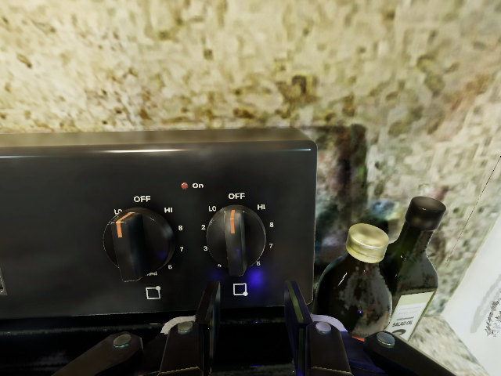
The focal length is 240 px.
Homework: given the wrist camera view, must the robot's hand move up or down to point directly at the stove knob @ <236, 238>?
up

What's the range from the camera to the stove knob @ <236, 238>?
roughly 16.7 cm

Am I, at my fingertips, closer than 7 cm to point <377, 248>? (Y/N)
N

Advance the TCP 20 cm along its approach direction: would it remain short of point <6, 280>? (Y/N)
N

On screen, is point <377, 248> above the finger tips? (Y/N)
Y

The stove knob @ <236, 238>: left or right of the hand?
left

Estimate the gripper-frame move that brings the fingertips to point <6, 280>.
20.0 cm to the left; 2.2 cm down; 6.7 cm forward

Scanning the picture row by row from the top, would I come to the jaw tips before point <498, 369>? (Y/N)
Y

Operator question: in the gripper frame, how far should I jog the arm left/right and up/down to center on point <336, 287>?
8.6 cm to the right; 5.1 cm down

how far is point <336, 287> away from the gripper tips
roughly 15.2 cm

